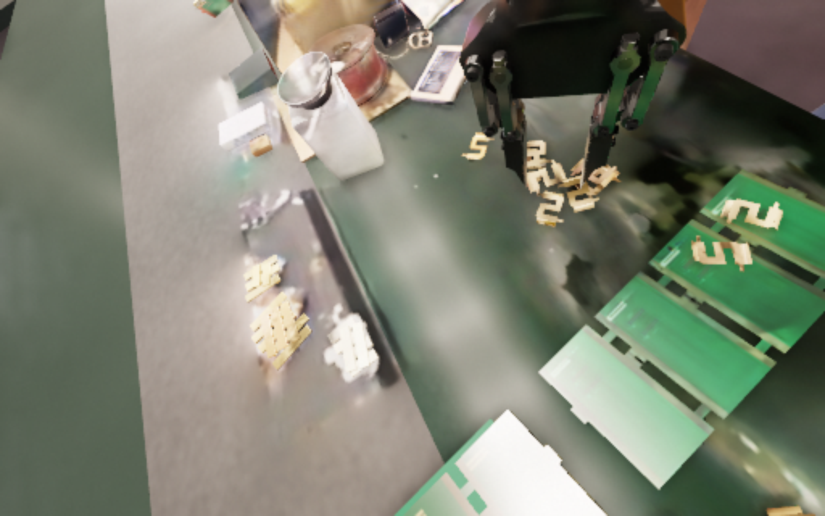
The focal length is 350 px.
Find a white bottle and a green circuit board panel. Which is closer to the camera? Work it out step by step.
White bottle: at (342, 142), depth: about 30.5 cm
Green circuit board panel: at (721, 374), depth: about 19.7 cm
Comparison: 19.7 < 30.5
Answer: green circuit board panel
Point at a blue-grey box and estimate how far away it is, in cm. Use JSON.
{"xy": [252, 78], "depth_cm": 44.6}
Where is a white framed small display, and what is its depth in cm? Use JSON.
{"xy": [434, 81], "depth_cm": 35.9}
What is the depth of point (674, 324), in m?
0.214
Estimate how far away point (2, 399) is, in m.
0.358
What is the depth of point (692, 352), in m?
0.206
